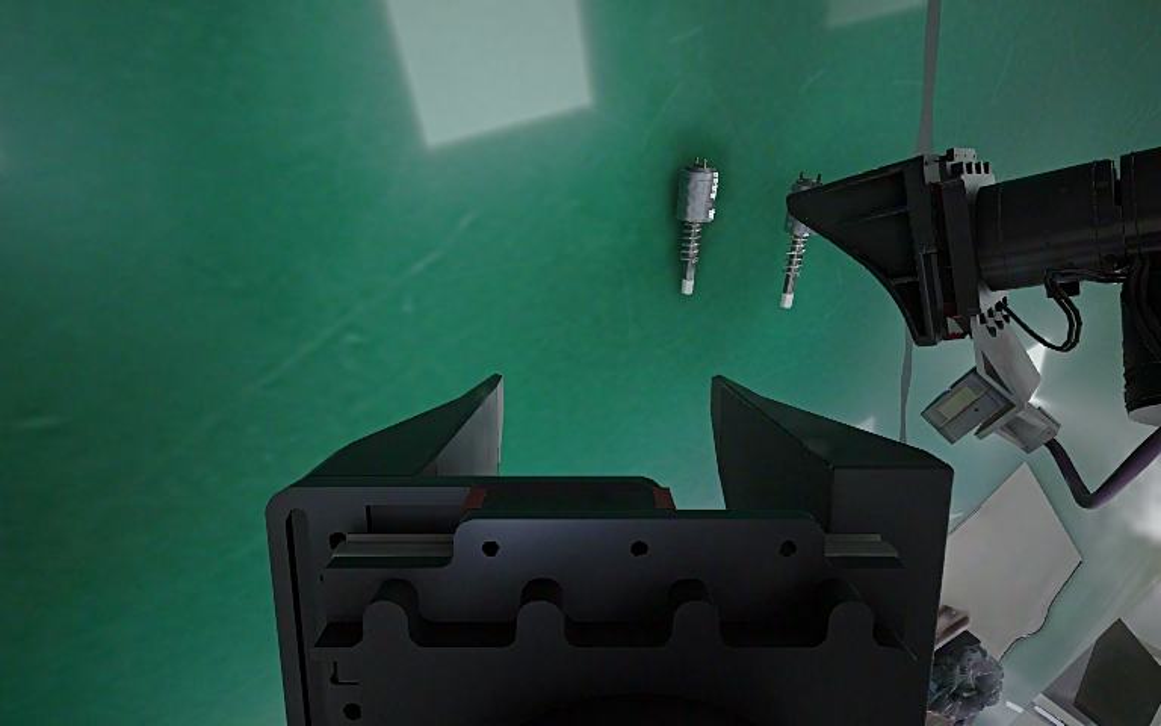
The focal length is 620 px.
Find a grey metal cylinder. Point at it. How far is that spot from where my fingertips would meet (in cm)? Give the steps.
Where the fingertips would meet: pixel (608, 421), depth: about 17.9 cm
Grey metal cylinder: pixel (702, 198), depth: about 38.5 cm
Forward = object depth - fingertip depth = 38.5 - 17.9 = 20.6 cm
Right of the fingertips: about 6.8 cm
Down from the fingertips: about -12.0 cm
Straight-line distance = sqrt(forward^2 + right^2 + down^2) = sqrt(20.6^2 + 6.8^2 + (-12.0)^2) = 24.8 cm
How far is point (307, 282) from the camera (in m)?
0.31
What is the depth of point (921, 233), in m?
0.32
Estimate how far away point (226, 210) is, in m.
0.28
